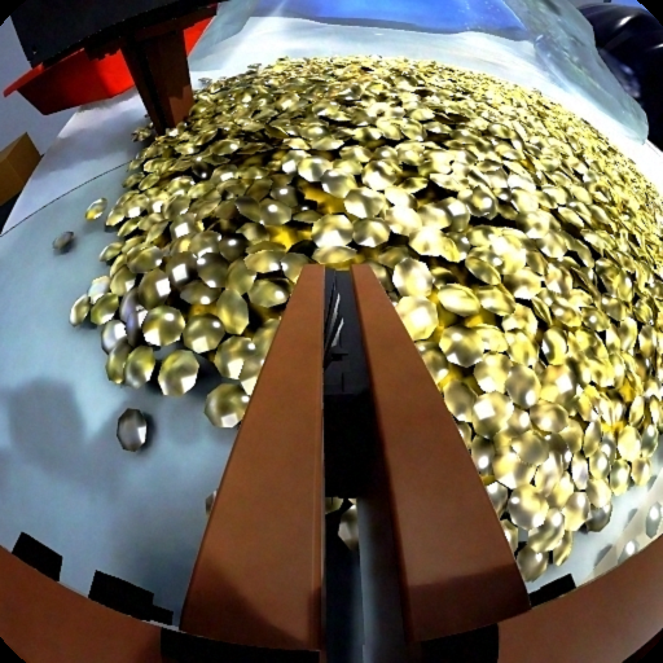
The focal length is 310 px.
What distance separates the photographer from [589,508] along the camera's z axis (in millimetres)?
61

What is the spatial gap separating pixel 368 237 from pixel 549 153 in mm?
108

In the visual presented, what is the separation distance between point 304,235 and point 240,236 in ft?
0.070

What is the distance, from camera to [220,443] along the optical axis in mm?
75

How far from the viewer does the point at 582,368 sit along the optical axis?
71 millimetres

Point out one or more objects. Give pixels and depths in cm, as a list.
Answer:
- grey gem (135,421): 7.1 cm

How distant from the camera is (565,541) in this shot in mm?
56

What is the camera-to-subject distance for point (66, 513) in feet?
0.199

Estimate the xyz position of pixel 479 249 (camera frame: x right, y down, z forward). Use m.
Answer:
(0.046, -0.025, 0.086)

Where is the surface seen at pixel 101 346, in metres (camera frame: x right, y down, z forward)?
(-0.076, 0.005, 0.083)

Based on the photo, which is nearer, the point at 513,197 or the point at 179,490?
the point at 179,490

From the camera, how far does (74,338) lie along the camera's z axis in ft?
0.285

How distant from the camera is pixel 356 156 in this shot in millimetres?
101

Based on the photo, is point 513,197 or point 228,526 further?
point 513,197

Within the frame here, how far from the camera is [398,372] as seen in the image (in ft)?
0.109

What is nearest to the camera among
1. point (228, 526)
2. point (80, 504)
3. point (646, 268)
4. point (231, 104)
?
point (228, 526)

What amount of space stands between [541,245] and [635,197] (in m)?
0.105

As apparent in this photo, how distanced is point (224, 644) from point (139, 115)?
28.5cm
